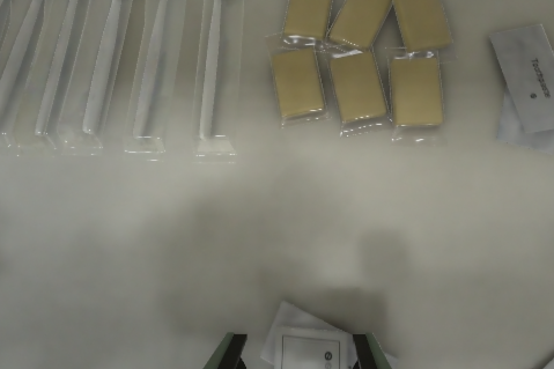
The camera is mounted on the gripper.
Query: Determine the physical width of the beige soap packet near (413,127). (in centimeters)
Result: 3.7 cm
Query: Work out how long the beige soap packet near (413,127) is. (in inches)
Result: 2.7 in
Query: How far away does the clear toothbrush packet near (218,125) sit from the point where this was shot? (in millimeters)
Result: 170 mm
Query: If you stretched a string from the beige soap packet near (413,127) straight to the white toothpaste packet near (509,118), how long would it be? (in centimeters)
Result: 7.3 cm
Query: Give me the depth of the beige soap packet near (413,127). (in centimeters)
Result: 16.4 cm
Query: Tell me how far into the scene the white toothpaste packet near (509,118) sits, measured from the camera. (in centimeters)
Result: 16.7 cm
